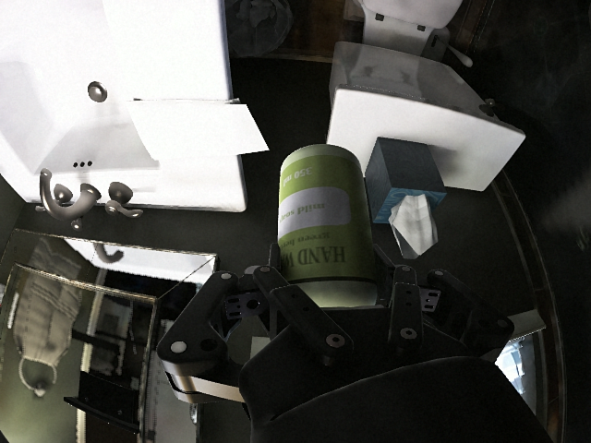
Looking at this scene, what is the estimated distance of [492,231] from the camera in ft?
1.75

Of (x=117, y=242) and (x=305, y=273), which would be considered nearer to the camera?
(x=305, y=273)

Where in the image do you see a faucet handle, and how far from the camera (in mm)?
(113, 208), 412 mm

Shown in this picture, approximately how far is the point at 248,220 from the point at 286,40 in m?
0.91

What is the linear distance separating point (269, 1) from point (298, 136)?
55.9cm

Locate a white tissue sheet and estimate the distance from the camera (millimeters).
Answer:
[420,227], 387 millimeters

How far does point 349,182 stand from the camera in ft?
0.51

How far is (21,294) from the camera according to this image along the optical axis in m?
0.33

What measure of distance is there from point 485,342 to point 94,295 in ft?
1.84

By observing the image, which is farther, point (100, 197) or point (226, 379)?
point (100, 197)

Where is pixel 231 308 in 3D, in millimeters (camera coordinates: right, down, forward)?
(-30, 41, 112)

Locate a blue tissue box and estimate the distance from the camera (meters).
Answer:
[389, 156], 0.426 meters

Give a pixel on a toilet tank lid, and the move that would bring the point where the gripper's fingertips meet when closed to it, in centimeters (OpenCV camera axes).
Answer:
(479, 140), offset (37.7, -19.6, 25.5)

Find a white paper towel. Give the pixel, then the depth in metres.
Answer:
(156,129), 0.318 metres

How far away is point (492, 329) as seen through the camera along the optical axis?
0.240 feet

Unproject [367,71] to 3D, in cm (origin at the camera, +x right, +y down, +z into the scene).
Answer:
(15.8, -33.1, 47.9)

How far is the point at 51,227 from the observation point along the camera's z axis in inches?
17.75

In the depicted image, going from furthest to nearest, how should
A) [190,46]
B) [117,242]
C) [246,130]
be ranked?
[117,242] → [246,130] → [190,46]

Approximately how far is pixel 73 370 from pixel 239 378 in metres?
0.51

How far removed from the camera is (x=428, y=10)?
464mm

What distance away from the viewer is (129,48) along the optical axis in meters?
0.21

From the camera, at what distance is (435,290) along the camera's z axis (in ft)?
0.38
